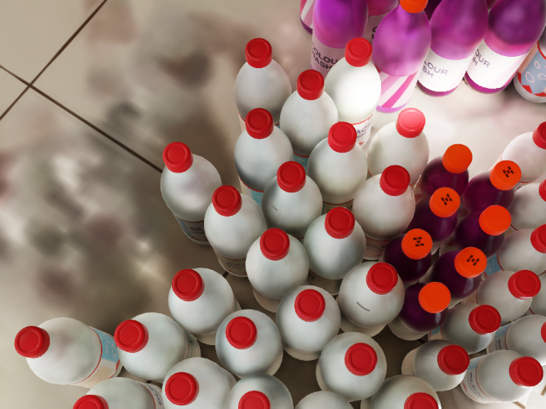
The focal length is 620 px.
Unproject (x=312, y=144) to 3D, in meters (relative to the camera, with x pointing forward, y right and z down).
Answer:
(0.712, 0.045, -0.069)

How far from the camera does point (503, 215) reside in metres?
0.652

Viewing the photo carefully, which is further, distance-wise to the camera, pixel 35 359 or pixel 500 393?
pixel 500 393

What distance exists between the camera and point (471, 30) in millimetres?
733

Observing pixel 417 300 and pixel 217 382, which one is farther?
pixel 417 300

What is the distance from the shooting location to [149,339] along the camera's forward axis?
58.8 cm

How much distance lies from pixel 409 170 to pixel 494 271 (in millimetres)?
174

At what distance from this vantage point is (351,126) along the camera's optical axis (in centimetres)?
62.4

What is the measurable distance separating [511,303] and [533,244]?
0.217 ft

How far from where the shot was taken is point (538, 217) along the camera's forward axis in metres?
0.694

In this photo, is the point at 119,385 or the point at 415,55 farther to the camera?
the point at 415,55

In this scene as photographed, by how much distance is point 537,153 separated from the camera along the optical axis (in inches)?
27.83

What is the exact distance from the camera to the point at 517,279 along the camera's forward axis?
2.061 ft

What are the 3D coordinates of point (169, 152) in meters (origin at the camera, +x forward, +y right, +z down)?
(0.621, -0.103, -0.052)

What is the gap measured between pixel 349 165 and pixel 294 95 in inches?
3.93

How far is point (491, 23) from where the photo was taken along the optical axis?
0.761 m

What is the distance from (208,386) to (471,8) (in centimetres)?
50.6
